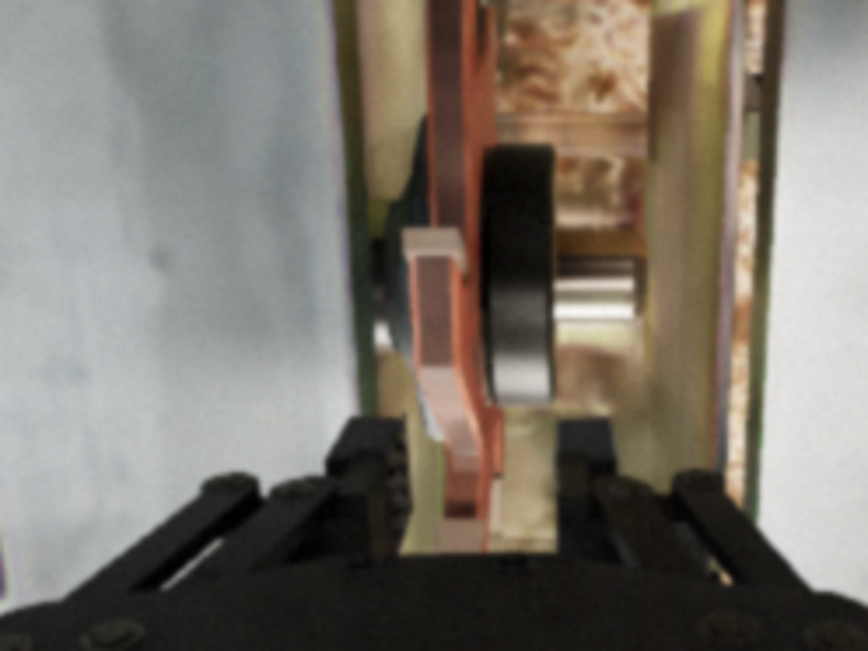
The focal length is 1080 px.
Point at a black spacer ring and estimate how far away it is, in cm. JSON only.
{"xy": [516, 166], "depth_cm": 25.6}
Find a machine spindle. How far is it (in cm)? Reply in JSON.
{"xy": [617, 264], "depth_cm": 26.8}
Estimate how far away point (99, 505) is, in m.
0.24
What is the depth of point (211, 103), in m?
0.22
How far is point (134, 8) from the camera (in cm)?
21.3
